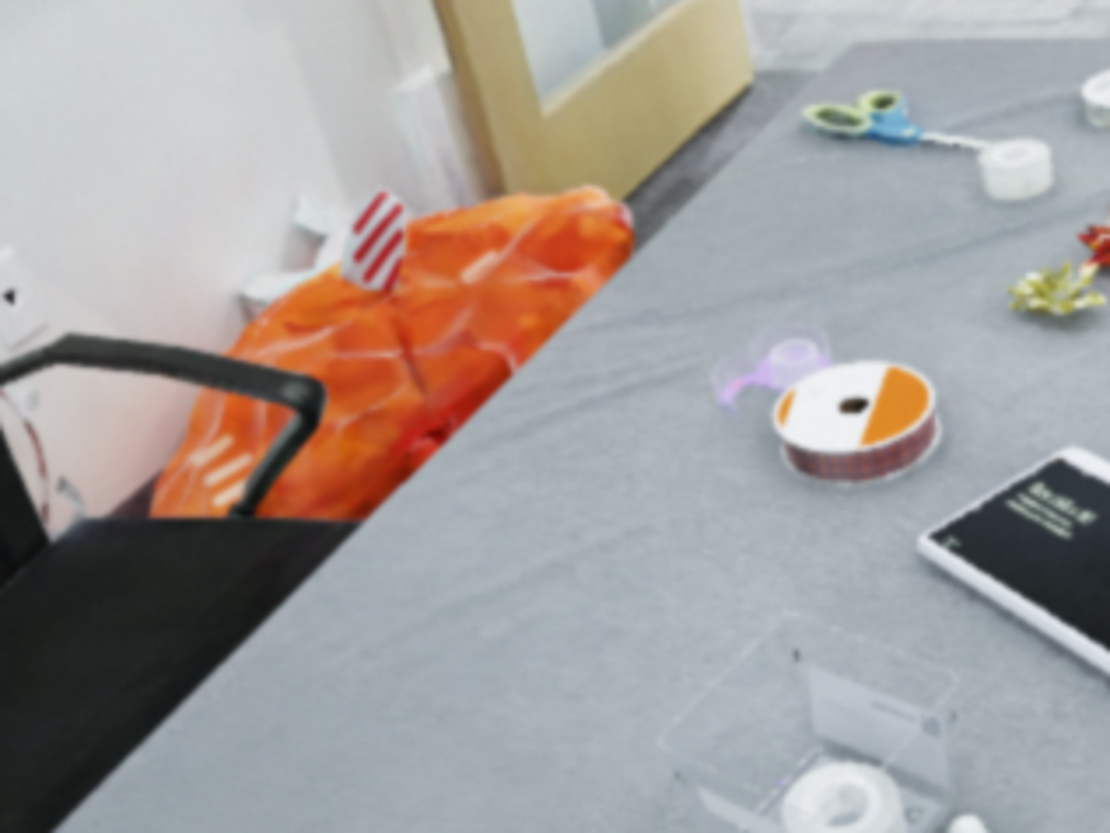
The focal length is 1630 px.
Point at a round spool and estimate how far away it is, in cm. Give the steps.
Pixel: (842, 421)
Endpoints: (781, 438), (934, 410)
Apparent size = √((934 - 781)² + (438 - 410)²) = 156 px
Physical size ≈ 9.3 cm
Distance from the camera = focal length × physical size / apparent size = 1630 × 9.3 / 156 = 97.2 cm
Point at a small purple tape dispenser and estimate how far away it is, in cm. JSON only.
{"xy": [765, 358], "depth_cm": 111.1}
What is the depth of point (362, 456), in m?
1.929
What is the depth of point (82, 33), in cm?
221.8
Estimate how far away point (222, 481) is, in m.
2.162
